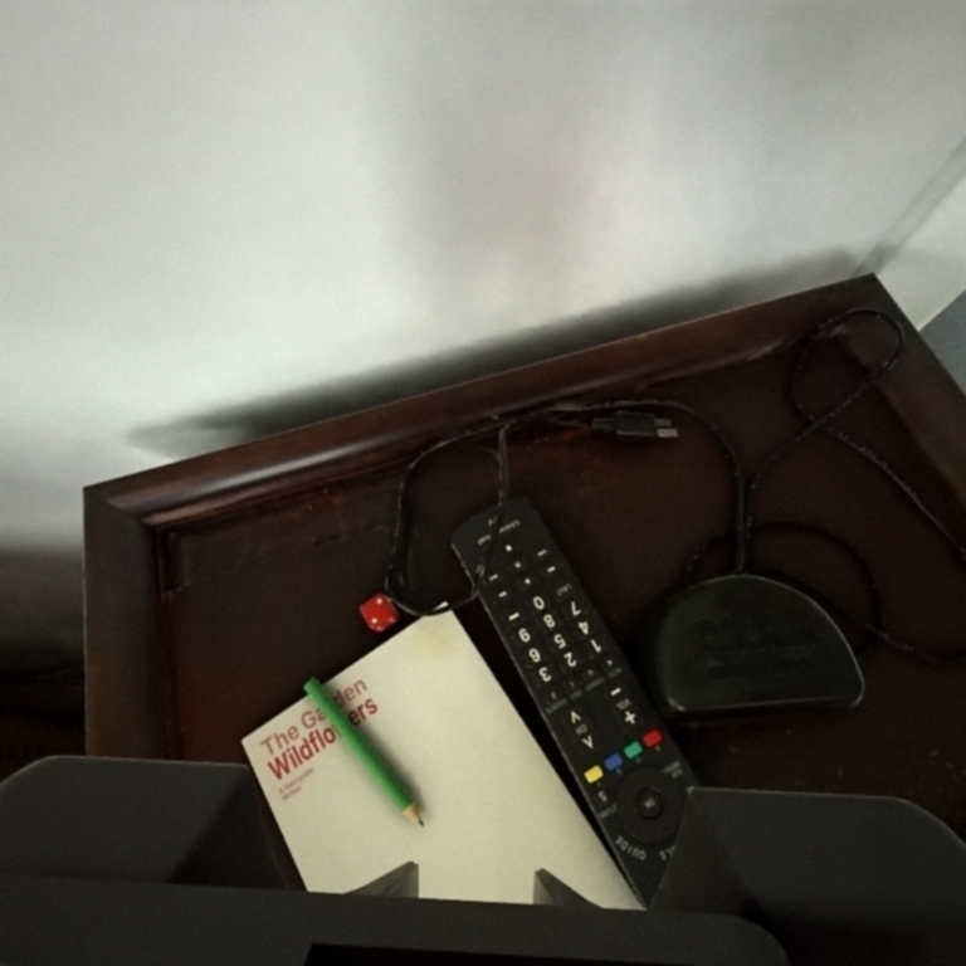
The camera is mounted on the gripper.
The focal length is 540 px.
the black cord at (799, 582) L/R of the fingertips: Right
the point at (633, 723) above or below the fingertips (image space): Above
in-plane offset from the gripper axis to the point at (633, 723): Right: 6.9 cm and down: 4.3 cm
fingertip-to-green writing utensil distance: 13.9 cm
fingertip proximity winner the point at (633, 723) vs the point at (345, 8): The point at (633, 723)
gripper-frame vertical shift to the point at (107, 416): Up: 8.9 cm
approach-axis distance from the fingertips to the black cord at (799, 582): 16.1 cm
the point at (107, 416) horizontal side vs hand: Left
